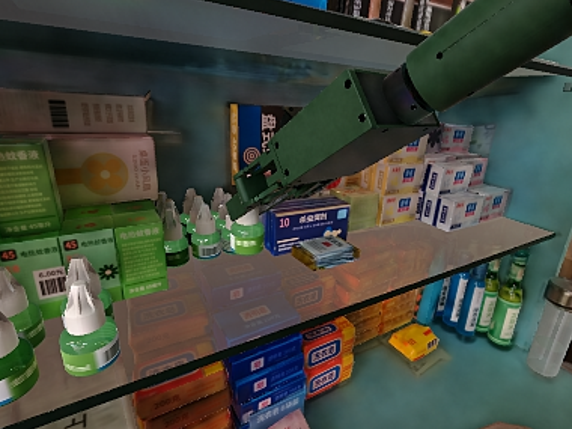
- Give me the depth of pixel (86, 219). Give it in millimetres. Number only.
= 360
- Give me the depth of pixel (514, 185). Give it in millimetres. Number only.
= 665
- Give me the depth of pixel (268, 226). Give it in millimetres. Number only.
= 483
